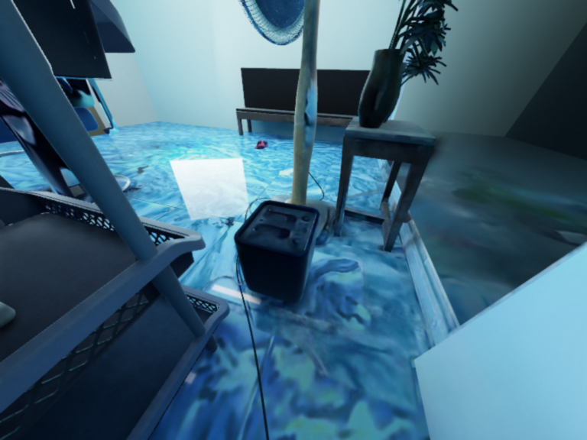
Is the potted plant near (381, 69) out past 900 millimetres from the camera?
No
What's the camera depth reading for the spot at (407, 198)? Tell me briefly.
618 millimetres from the camera.
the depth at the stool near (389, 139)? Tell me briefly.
529 millimetres from the camera.
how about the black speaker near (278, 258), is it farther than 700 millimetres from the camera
No
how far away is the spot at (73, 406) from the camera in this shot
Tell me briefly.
365 millimetres, roughly.
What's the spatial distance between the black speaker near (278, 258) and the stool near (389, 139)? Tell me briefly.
I get 494 millimetres.
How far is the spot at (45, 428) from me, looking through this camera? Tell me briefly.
Roughly 339 millimetres from the viewpoint.
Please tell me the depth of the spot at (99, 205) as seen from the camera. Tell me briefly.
About 183 millimetres.
